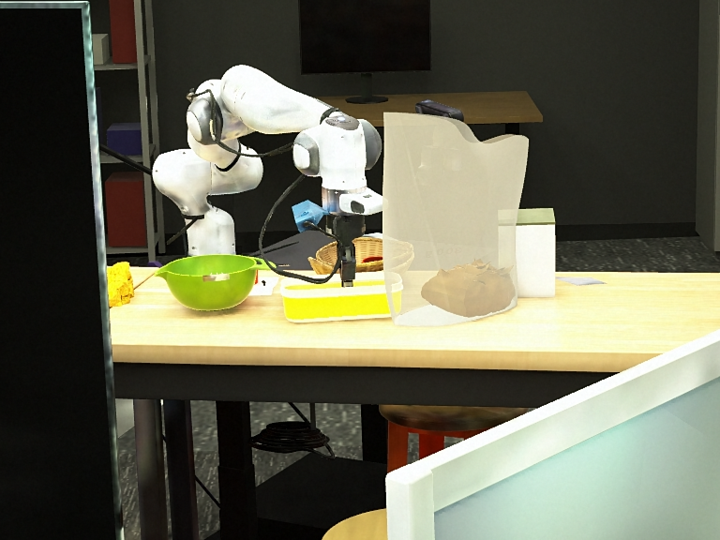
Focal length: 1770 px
1. What's the z-distance of the translucent plastic bag near (443, 268) from the camera?
A. 7.12 metres
B. 3.41 metres
C. 4.93 metres
B
2. Which of pixel (575, 333) and pixel (35, 206) is at the greater distance from the camera?
A. pixel (35, 206)
B. pixel (575, 333)
B
3. How far is the green bowl near (191, 281) beyond pixel (101, 488) as seen from the camera?
A. 1.51 metres
B. 1.00 metres
C. 0.66 metres
B
4. Range to pixel (336, 217)?
A. 6.08 metres
B. 1.12 metres
C. 3.45 metres
D. 1.96 metres
C
5. What's the camera's distance to pixel (351, 165)?
A. 1.59 metres
B. 3.42 metres
C. 2.33 metres
D. 5.01 metres
B
6. Pixel (564, 348) — depth?
A. 3.25 metres
B. 1.94 metres
A
7. Give me the depth of pixel (217, 240).
A. 4.13 metres
B. 6.22 metres
C. 2.75 metres
A
